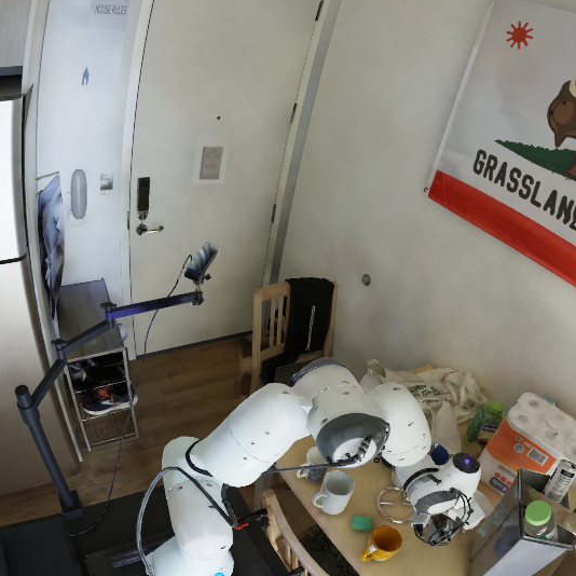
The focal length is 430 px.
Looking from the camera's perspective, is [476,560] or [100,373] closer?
[476,560]

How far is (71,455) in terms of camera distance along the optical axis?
1699mm

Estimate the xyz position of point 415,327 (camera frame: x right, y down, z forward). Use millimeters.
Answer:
(586, 182, 1899)

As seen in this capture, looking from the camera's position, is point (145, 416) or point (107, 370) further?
point (145, 416)

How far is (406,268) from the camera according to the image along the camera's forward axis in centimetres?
190.2

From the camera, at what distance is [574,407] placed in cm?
123.7

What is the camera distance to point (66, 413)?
1770 mm

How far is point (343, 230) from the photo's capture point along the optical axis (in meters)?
2.269

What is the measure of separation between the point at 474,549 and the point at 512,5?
189.0 cm

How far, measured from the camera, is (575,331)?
1215mm

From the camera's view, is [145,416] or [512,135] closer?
[512,135]

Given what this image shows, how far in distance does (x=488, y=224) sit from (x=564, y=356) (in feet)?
1.890

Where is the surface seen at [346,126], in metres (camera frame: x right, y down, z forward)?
(0.282, -0.850, 2.134)

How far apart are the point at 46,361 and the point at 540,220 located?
1868mm

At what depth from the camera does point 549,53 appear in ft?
3.683

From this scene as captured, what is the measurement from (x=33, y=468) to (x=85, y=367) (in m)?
0.558

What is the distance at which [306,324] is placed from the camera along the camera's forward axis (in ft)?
7.021
